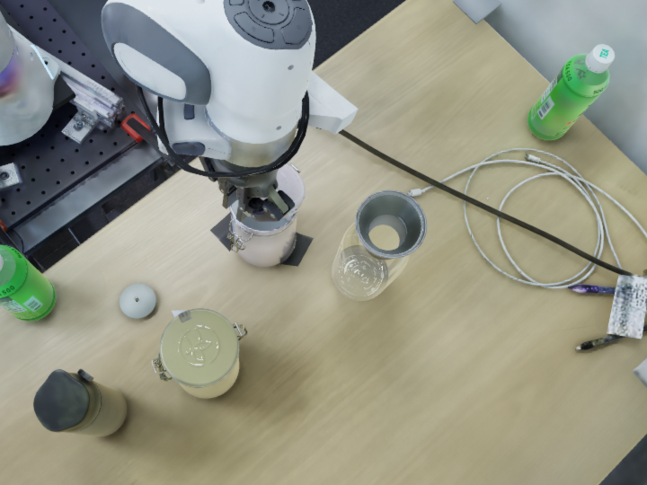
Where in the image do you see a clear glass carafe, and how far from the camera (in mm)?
(361,269), 920 mm

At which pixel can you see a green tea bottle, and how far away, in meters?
[551,124], 1.130 meters

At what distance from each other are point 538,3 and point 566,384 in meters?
0.594

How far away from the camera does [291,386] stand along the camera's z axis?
1.032 m

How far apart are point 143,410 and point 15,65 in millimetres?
485

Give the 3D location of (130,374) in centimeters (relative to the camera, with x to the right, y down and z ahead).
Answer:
(-26.5, 18.1, 101.7)

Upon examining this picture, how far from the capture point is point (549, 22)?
118.6 centimetres

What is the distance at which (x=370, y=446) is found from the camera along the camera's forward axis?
101.8cm

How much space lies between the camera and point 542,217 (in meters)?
1.142

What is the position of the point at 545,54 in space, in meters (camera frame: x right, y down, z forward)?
(0.371, -0.314, 1.241)

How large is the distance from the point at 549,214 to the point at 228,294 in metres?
0.505

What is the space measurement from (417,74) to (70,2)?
571 millimetres

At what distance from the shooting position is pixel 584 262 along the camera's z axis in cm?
112.7

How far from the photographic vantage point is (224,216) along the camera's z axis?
109.6 cm

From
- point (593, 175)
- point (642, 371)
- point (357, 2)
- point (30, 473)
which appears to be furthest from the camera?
point (357, 2)

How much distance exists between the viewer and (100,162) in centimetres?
110.3

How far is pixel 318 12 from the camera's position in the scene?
209.2 centimetres

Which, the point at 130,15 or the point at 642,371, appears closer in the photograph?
the point at 130,15

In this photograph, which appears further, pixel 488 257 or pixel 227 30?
pixel 488 257

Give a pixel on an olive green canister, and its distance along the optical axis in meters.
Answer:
[188,339], 0.870 meters
